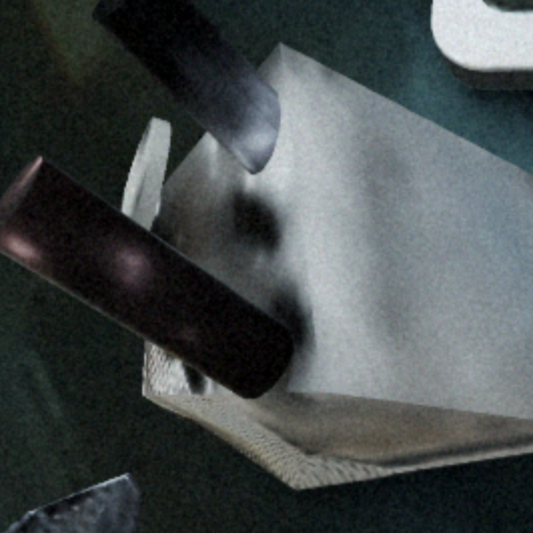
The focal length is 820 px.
[request] the depth at the knife handle seen at (201, 313)?
[reply] around 14.0 cm
[request] Determine whether the knife handle seen at (201, 313) is narrower than 3 cm.
[reply] yes
[request] The knife handle seen at (201, 313) — real length?
[reply] around 5.5 cm
